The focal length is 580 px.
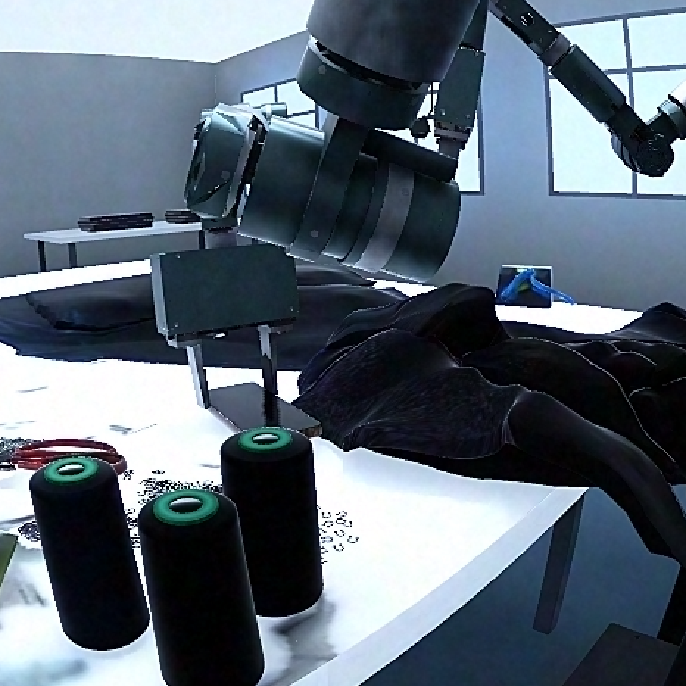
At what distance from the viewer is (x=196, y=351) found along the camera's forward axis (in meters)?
0.58

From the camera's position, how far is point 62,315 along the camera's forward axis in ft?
3.22

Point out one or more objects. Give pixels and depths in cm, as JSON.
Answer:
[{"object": "black garment", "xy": [502, 395], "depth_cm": 47.6}, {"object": "dark garment", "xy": [13, 320], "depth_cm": 103.6}, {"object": "black thread cone", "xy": [206, 611], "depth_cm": 24.1}]

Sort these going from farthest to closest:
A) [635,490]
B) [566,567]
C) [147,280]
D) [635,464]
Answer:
1. [147,280]
2. [566,567]
3. [635,464]
4. [635,490]

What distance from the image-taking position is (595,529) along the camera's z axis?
159.6 centimetres

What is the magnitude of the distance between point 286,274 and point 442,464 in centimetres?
26.1

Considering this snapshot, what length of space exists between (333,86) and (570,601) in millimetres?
1444

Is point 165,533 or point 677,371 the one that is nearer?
point 165,533

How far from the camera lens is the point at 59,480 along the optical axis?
0.27 m

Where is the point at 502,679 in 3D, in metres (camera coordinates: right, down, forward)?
(0.349, 0.726, 1.077)

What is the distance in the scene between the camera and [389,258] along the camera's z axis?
0.28 meters

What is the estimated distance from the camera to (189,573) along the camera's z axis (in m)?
0.23

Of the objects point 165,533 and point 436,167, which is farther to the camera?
point 436,167

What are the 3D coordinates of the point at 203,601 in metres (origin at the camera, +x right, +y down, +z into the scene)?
(-0.060, 0.118, 0.239)

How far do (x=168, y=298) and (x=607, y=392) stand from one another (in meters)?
0.44

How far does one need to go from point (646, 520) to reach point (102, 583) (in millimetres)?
349

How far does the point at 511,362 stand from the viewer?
22.80 inches

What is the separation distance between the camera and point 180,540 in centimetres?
23.1
